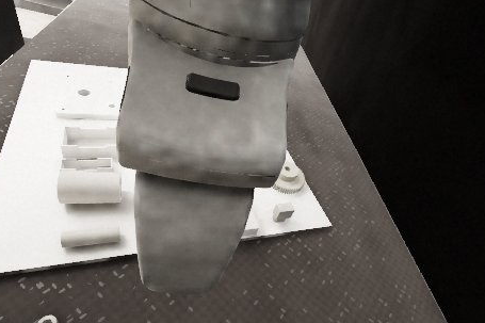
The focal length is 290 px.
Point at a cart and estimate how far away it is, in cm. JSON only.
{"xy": [46, 1], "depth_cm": 142.7}
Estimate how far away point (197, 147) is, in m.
0.102
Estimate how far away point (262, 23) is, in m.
0.115
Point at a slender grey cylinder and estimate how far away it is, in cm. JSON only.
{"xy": [93, 237], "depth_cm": 27.7}
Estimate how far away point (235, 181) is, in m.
0.112
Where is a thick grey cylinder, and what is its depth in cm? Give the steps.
Position in the image: (69, 191)
Opposite edges: (89, 172), (89, 203)
Apparent size = 203 - 172 = 31 px
True size ≈ 3.2 cm
Distance from the camera = focal length * true size / apparent size = 290 * 3.2 / 31 = 29.9 cm
